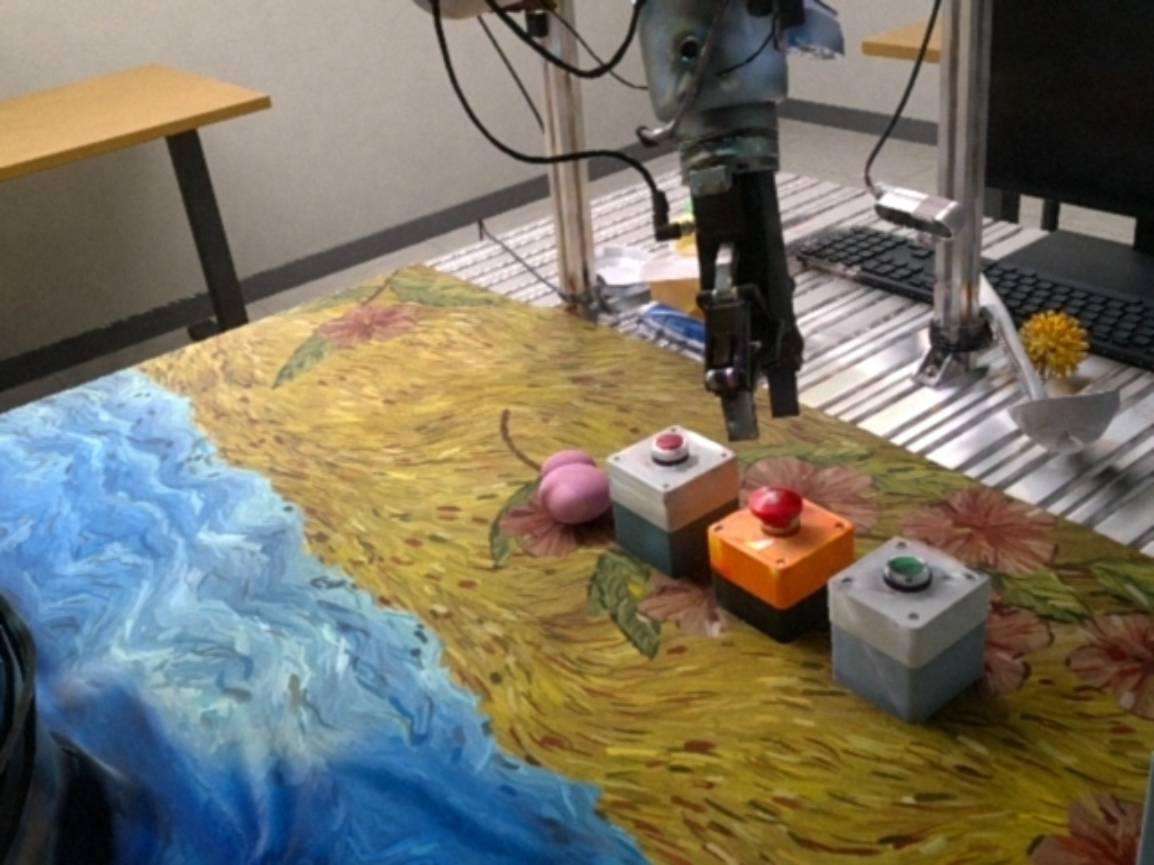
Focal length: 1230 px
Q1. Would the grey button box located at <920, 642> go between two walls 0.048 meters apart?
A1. no

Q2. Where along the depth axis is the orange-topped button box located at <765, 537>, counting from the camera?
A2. approximately 0.860 meters

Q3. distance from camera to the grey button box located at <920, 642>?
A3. approximately 0.742 meters

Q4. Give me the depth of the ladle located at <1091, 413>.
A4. approximately 0.966 meters

